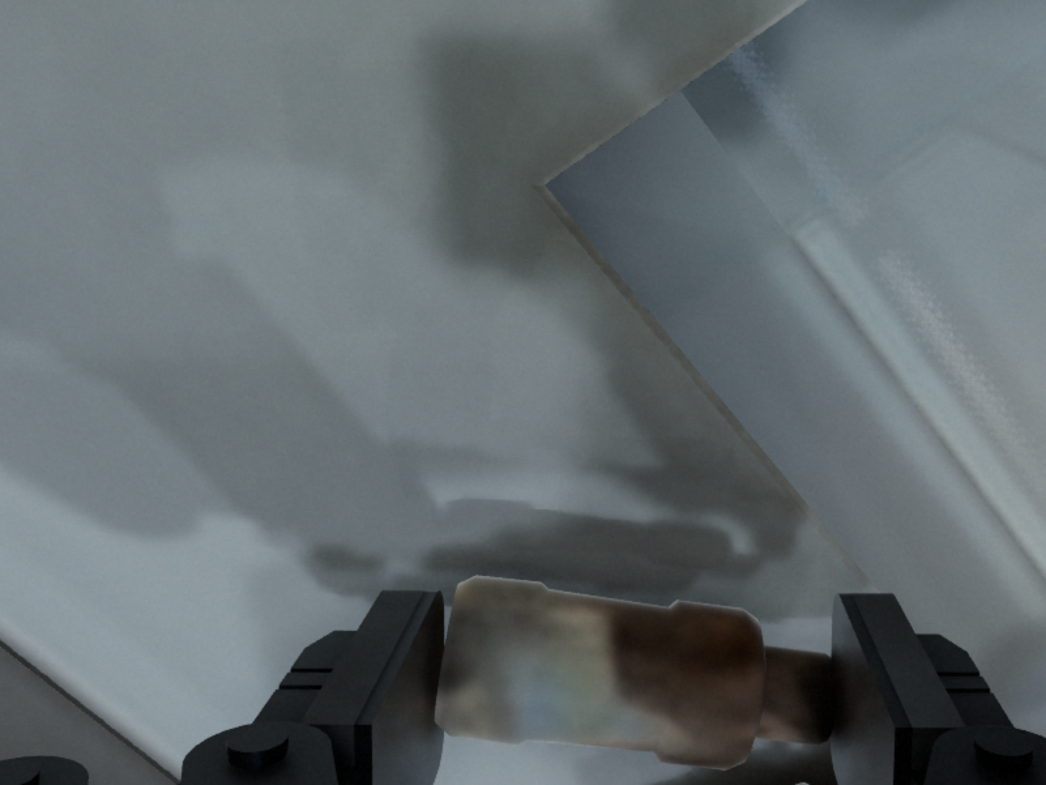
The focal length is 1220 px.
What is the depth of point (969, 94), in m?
0.281
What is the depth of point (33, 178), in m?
0.139
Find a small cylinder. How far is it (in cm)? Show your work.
Position in the image: (700, 690)
Edge pixels: (444, 652), (835, 703)
Apparent size = sqrt((835 - 444)^2 + (703 - 652)^2) = 394 px
Physical size ≈ 4.7 cm
Depth = focal length * physical size / apparent size = 1220 * 4.7 / 394 = 14.6 cm
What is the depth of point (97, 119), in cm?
13.6
